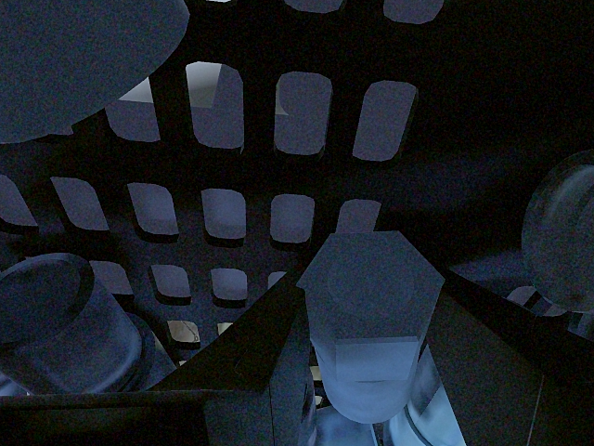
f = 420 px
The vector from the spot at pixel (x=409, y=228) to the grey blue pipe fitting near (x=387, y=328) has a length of 3 centimeters.
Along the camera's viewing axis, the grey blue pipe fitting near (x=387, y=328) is 8 centimeters out.
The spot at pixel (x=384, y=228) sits 10 centimeters from the camera.
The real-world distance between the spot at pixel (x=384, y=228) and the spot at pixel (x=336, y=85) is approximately 4 centimeters.
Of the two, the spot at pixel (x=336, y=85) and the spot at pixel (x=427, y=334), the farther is the spot at pixel (x=427, y=334).
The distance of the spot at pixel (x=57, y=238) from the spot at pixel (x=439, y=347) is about 9 centimeters.
